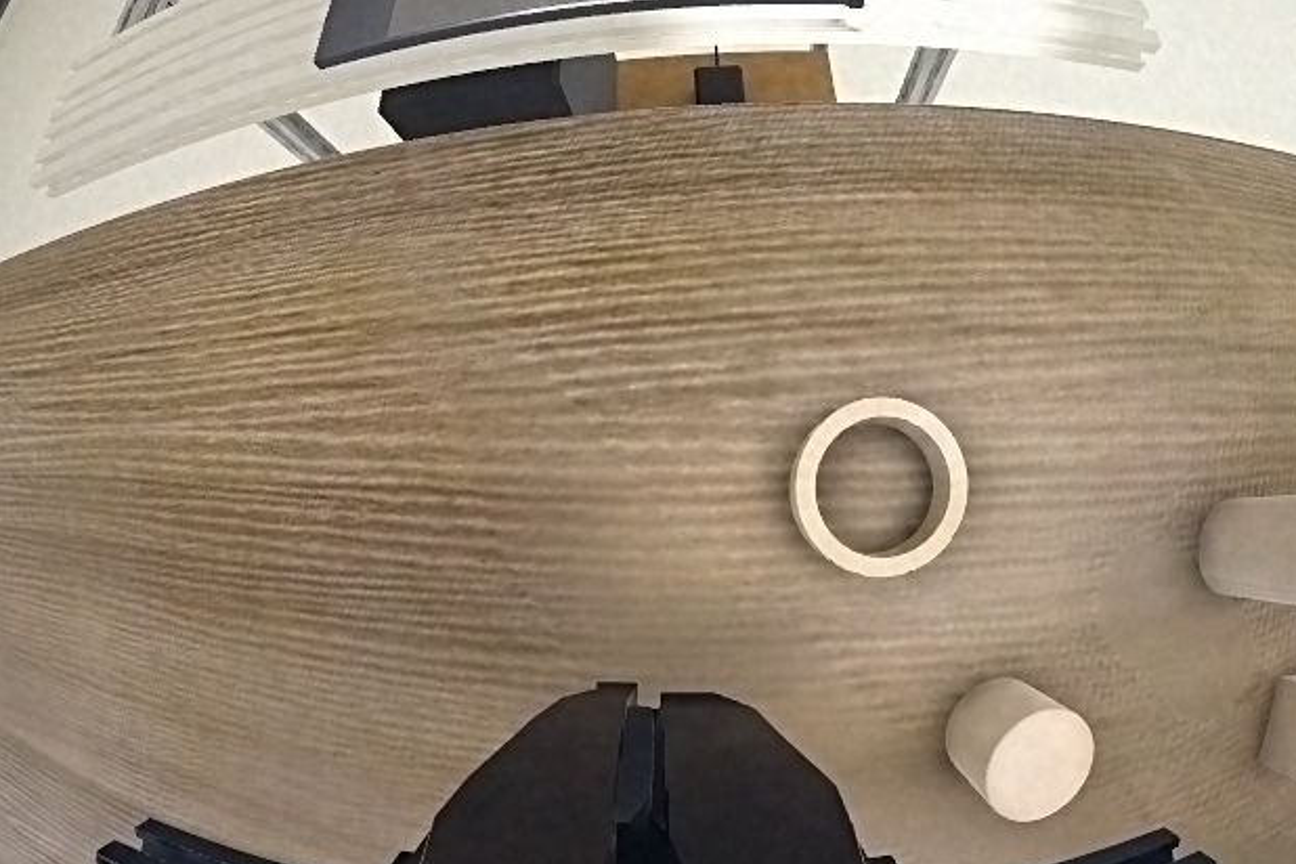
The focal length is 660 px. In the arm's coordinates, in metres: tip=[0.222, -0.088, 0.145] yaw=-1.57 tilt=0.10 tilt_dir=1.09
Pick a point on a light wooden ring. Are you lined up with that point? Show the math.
Light wooden ring: pixel (936, 454)
Spot straight below the gripper: (688, 644)
Offset right in the picture ≈ 0.060 m
Offset up in the picture ≈ 0.047 m
Picture right, in the arm's axes = (cos(yaw), sin(yaw)) = (cos(-1.57), sin(-1.57)) = (0.001, -1.000)
Picture up, in the arm's axes = (-sin(yaw), cos(yaw)) = (1.000, 0.001)
Move = offset right * picture right + offset up * picture up = 0.060 * (0.001, -1.000) + 0.047 * (1.000, 0.001) = (0.047, -0.060) m
New position = tip + move = (0.222, -0.088) + (0.047, -0.060) = (0.269, -0.148) m
Length of the move = sqrt(0.047^2 + (-0.060)^2) = 0.076 m
Lined up (within 0.02 m)? 0.076 >= 0.02, so no
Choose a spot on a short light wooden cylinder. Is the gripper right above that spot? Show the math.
Short light wooden cylinder: pixel (1028, 762)
Spot straight below the gripper: (688, 644)
Offset right in the picture ≈ 0.078 m
Offset up in the picture ≈ -0.025 m
Picture right, in the arm's axes = (cos(yaw), sin(yaw)) = (cos(-1.57), sin(-1.57)) = (0.001, -1.000)
Picture up, in the arm's axes = (-sin(yaw), cos(yaw)) = (1.000, 0.001)
Move = offset right * picture right + offset up * picture up = 0.078 * (0.001, -1.000) + (-0.025) * (1.000, 0.001) = (-0.025, -0.078) m
New position = tip + move = (0.222, -0.088) + (-0.025, -0.078) = (0.197, -0.166) m
Length of the move = sqrt((-0.025)^2 + (-0.078)^2) = 0.082 m
Lined up (within 0.02 m)? 0.082 >= 0.02, so no
